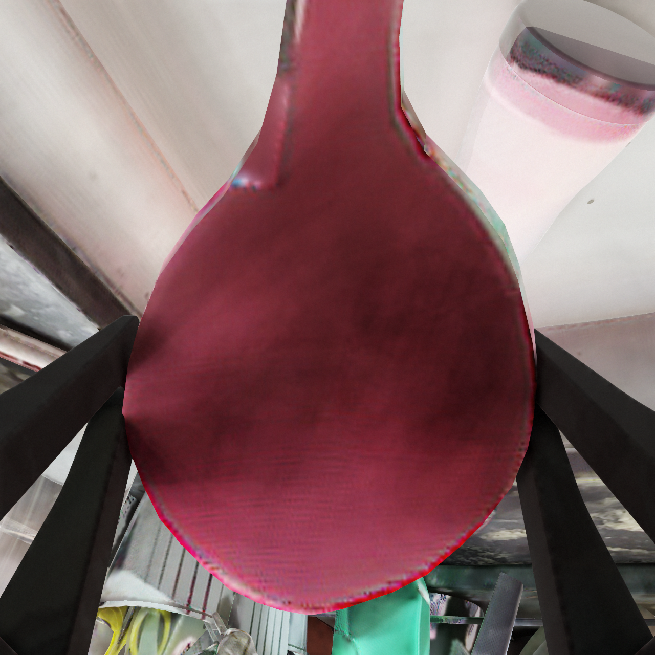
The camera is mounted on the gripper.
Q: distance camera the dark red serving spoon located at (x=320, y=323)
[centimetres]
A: 10.4 centimetres from the camera.
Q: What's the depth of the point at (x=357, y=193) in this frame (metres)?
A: Approximately 0.093 metres.
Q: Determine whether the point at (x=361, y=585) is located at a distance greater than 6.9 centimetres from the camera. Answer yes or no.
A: yes
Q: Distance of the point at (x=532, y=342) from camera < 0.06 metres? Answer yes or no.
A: no
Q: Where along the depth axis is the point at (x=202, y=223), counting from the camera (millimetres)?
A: That's 97 millimetres.
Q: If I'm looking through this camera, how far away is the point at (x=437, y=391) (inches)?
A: Looks like 4.1 inches.
